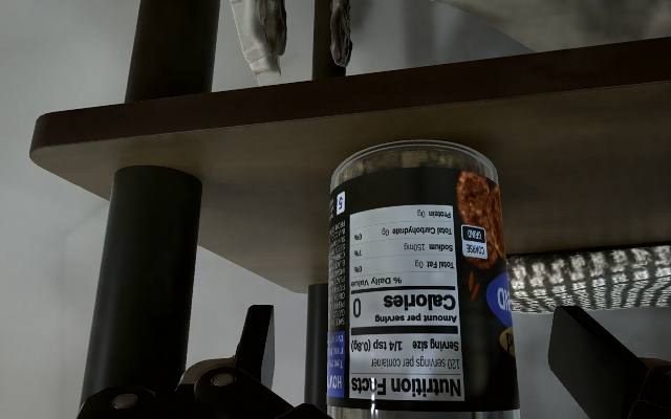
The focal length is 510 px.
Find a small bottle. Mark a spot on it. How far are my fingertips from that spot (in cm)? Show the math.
Where the fingertips would meet: at (406, 313), depth ~ 16.9 cm
Small bottle: at (450, 260), depth ~ 12.9 cm
Forward = object depth - fingertip depth = 12.9 - 16.9 = -4.0 cm
Right of the fingertips ~ 0.5 cm
Down from the fingertips ~ -2.2 cm
Total distance = sqrt(forward**2 + right**2 + down**2) = sqrt((-4.0)**2 + 0.5**2 + (-2.2)**2) = 4.6 cm
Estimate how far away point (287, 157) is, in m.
0.16
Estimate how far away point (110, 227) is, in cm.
16.1
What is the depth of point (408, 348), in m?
0.12
